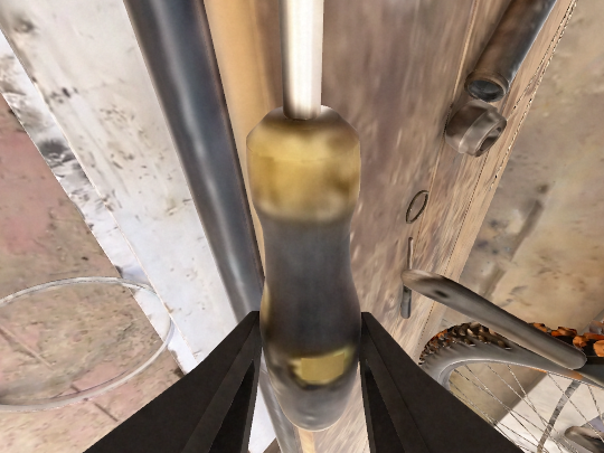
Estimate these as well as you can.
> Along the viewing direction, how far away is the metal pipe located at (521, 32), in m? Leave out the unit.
0.172
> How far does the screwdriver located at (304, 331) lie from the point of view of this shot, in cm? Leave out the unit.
8.2
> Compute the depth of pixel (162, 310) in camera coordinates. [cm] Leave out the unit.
115.6
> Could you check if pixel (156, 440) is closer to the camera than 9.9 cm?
yep
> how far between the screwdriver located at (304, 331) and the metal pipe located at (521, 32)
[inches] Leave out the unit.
8.1
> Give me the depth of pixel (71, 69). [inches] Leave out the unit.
13.8
